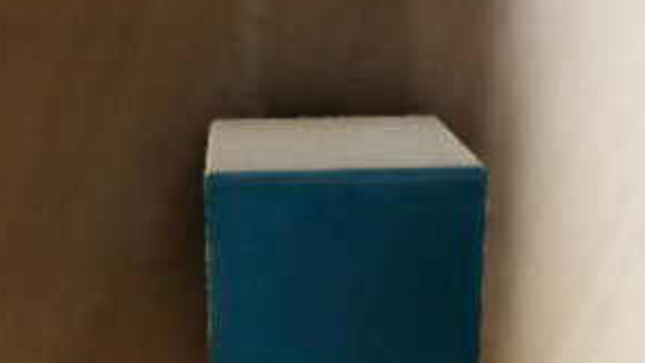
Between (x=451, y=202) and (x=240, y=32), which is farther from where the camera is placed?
(x=240, y=32)

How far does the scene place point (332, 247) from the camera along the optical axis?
0.111 m

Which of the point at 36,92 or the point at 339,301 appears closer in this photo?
the point at 339,301

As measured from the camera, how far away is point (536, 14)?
0.449 ft

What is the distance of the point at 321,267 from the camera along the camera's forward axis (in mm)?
111

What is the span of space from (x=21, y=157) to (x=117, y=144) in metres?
0.013

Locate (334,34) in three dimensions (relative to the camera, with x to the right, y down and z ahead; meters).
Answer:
(0.002, -0.019, 0.135)

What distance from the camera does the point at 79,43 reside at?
13.3 centimetres

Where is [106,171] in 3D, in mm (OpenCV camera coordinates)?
(-29, -1, 137)

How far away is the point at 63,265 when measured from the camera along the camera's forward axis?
0.140m

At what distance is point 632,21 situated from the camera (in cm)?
13.8

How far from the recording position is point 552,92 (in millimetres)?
140

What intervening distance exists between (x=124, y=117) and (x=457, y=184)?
4.8 centimetres

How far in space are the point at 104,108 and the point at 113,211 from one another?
0.014 m

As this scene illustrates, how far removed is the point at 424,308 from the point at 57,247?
0.054m

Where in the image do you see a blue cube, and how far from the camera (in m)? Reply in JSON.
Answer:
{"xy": [399, 207], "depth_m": 0.110}

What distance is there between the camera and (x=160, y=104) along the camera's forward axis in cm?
13.6
